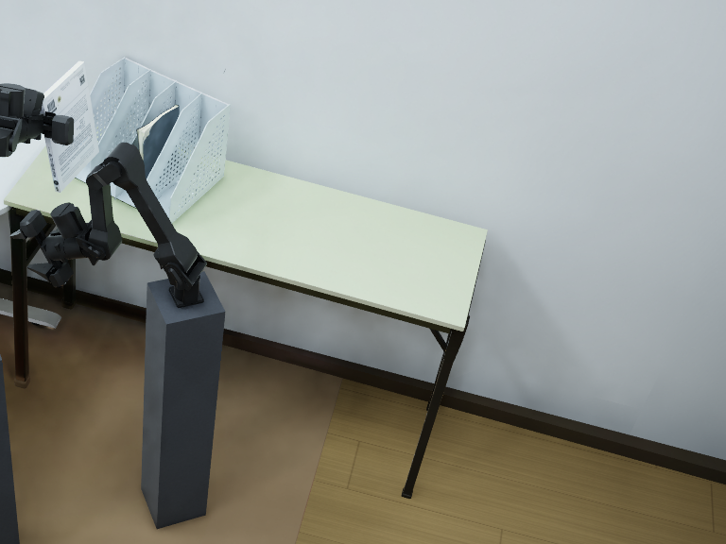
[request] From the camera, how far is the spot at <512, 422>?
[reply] 3.46 m
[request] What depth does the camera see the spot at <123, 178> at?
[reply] 2.33 m
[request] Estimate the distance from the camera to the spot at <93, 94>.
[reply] 2.86 m
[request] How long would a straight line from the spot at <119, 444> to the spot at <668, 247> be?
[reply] 1.61 m
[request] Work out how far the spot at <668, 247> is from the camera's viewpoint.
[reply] 2.97 m
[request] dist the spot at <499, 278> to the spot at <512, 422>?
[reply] 0.55 m
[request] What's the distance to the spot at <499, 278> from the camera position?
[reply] 3.16 m
